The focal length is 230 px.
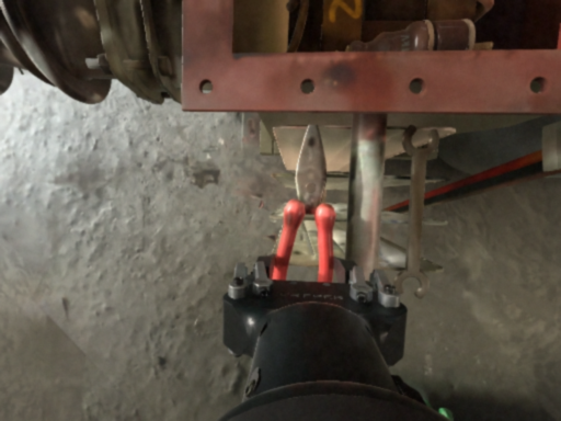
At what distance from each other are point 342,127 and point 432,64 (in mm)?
94

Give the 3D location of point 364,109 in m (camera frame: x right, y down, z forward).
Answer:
(0.061, -0.073, 0.163)

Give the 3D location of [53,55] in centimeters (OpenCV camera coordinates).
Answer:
(-20.2, -13.8, 20.0)

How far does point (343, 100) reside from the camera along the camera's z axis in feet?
0.536

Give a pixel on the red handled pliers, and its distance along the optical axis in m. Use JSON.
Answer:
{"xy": [309, 157], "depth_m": 0.212}

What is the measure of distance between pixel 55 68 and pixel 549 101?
0.390 metres

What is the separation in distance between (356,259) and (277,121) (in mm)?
209

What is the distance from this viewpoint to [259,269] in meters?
0.141

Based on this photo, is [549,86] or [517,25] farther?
[517,25]

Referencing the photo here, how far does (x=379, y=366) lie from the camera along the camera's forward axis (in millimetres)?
63

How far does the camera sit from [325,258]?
0.215 m

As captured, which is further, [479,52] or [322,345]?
[479,52]

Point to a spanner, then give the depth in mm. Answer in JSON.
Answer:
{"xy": [413, 224], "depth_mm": 238}

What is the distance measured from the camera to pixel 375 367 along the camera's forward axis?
61 millimetres

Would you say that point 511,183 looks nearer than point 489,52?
No

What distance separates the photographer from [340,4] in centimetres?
24.1

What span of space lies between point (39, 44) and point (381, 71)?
27.7 cm

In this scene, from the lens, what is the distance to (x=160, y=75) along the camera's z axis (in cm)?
19.9

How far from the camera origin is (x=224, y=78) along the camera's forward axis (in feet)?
0.559
